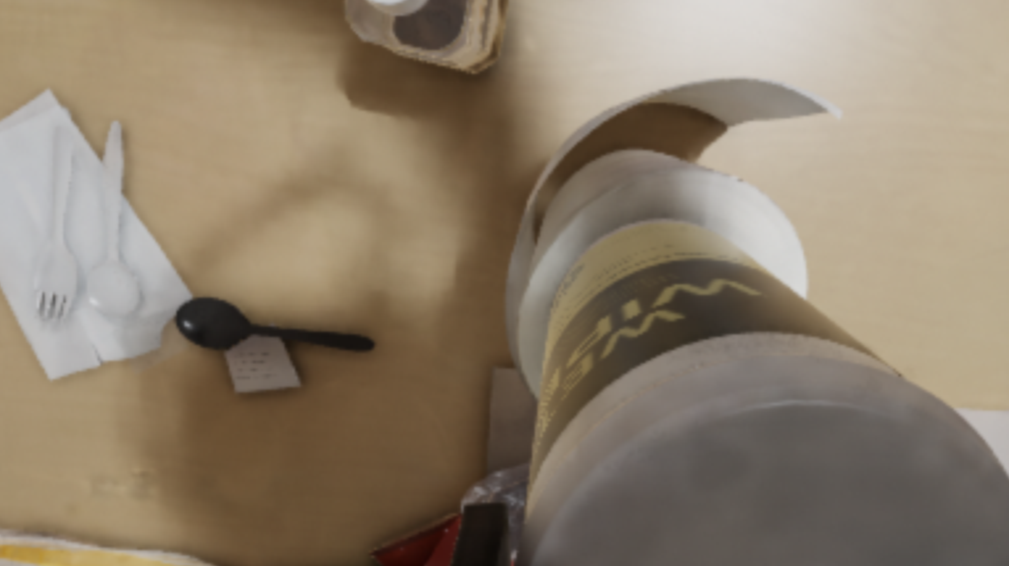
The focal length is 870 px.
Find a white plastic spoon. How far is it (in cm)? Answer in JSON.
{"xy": [109, 285], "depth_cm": 60.3}
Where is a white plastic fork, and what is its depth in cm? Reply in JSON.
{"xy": [54, 275], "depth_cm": 59.9}
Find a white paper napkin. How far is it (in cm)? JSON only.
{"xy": [9, 204], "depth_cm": 58.7}
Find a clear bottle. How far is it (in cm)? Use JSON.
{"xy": [459, 6], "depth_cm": 40.2}
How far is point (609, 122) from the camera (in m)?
0.58
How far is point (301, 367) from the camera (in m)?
0.63
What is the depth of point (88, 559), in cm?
65.6
